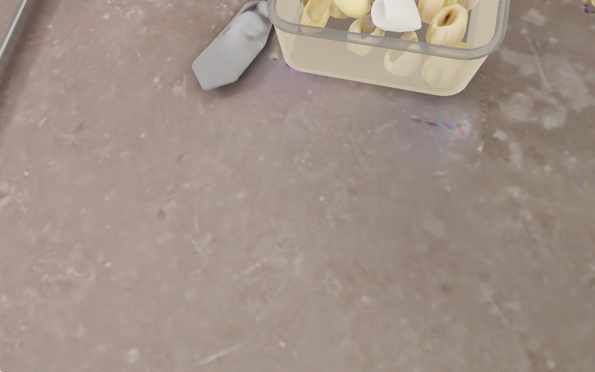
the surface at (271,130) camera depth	3.5 in
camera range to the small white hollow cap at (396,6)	3.0 in
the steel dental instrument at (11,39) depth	4.1 in
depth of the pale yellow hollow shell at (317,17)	3.5 in
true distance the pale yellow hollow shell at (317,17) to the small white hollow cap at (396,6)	0.9 in
